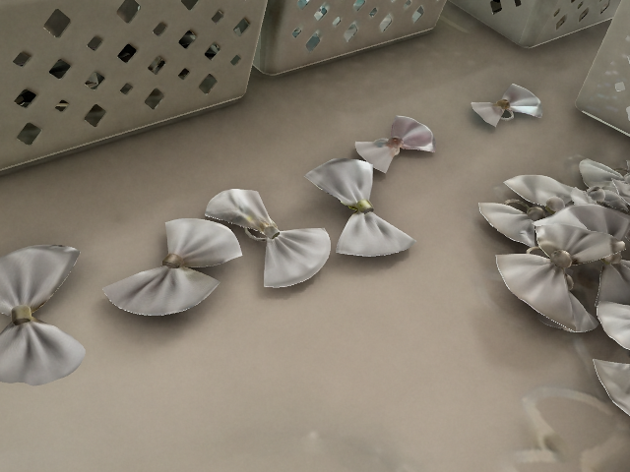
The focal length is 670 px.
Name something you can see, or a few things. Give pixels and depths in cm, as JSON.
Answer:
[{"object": "white bow", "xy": [282, 265], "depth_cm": 21.7}]

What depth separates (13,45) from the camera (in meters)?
0.196

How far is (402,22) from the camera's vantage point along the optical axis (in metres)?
0.336

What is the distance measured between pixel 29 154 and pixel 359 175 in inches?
4.58

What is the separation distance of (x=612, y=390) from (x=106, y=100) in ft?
0.634

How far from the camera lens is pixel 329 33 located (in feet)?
0.996

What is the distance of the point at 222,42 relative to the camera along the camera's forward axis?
0.827 feet

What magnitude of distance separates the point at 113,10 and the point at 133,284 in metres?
0.087

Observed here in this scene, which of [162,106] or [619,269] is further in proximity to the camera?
[162,106]

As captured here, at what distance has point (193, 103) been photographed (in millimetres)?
265

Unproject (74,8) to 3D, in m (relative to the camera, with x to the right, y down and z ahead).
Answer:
(-0.073, -0.069, 0.201)

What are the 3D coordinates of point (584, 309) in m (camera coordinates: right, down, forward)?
(0.092, 0.025, 0.229)

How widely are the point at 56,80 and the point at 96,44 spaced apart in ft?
0.060

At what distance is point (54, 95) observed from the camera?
0.718 feet

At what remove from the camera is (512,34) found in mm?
366

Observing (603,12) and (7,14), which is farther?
(603,12)

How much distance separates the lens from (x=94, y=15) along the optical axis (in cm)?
20.7

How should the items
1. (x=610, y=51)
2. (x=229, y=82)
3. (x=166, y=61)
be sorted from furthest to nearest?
(x=610, y=51), (x=229, y=82), (x=166, y=61)
